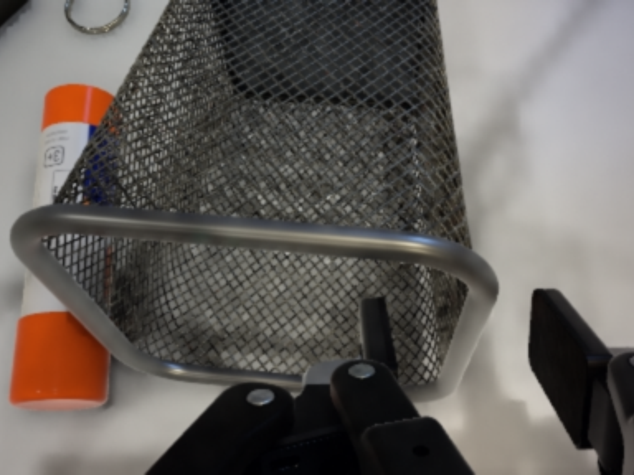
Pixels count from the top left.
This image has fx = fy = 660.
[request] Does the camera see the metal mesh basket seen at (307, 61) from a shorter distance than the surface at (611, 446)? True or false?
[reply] false
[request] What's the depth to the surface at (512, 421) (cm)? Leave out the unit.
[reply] 20
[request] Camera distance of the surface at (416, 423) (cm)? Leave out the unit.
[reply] 10
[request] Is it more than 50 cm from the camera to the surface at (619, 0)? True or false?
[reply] false
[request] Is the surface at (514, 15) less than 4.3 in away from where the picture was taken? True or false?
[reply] false
